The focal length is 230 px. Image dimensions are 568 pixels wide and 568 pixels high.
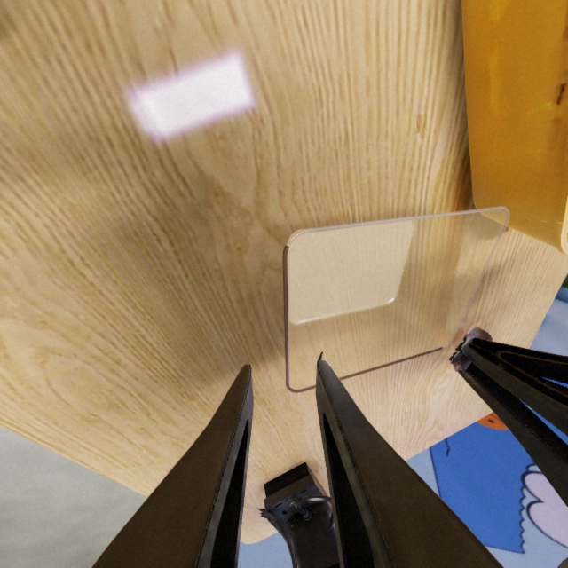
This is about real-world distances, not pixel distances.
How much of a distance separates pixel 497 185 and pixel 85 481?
2.061 m

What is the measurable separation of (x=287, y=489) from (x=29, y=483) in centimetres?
174.3

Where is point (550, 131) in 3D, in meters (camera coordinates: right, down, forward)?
(0.127, -0.072, 0.109)

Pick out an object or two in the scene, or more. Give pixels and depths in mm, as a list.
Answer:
- clear rectangular slab [387, 276]: 192 mm

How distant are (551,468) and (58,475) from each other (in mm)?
1941

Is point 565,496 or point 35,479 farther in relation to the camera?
point 35,479

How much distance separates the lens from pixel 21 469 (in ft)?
3.662

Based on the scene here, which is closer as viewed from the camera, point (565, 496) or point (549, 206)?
point (565, 496)

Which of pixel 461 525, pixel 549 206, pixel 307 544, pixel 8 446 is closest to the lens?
pixel 461 525

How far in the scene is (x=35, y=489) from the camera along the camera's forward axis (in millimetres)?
1209

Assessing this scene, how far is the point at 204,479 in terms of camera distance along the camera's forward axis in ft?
0.163

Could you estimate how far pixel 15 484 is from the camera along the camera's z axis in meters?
1.150

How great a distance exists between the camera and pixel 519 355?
10.9cm

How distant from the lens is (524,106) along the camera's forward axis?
114 millimetres

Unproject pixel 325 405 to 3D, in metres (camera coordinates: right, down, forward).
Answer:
(0.014, 0.042, 0.080)

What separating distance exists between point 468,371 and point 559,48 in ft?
0.467

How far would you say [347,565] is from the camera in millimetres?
66

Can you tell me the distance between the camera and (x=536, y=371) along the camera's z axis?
108 mm
